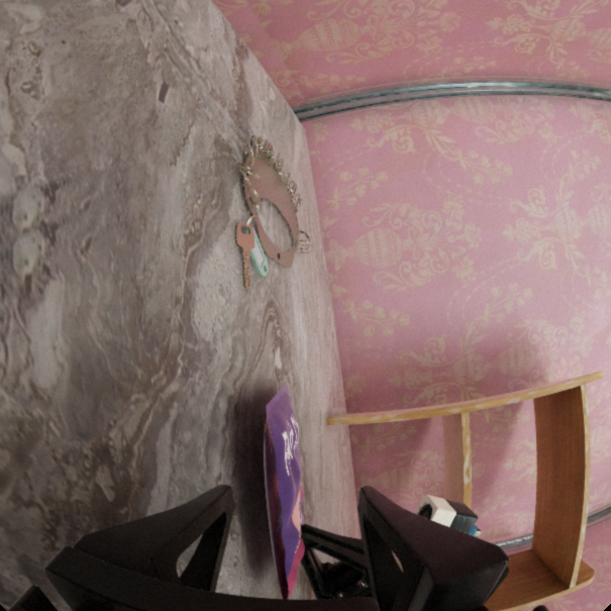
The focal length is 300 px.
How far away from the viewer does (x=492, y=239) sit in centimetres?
52.3

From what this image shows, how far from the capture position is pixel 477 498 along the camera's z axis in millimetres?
590

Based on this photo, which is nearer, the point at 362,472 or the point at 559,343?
the point at 559,343

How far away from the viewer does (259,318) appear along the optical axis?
0.839ft

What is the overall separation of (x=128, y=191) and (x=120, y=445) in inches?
4.52

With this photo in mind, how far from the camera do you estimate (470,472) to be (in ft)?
1.142

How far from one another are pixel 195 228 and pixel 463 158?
576 mm

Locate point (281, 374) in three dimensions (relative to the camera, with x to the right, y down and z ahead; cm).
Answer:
(-2.3, 6.6, 28.9)

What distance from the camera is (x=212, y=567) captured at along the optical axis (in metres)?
0.079

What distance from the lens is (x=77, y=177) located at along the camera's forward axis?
0.299ft

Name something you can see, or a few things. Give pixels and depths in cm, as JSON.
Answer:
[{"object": "wooden shelf", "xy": [561, 507], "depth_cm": 32.2}, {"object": "brown keyring", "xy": [253, 184], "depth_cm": 26.2}]

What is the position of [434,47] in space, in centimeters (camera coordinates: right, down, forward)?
(23.1, -44.8, 36.4)

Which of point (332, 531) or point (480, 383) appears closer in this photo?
point (332, 531)

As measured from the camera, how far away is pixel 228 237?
8.58 inches

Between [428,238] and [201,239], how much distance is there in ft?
1.625

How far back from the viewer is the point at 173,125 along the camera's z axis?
15.3 cm

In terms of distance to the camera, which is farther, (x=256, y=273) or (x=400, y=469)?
(x=400, y=469)

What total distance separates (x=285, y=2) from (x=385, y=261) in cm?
48.9
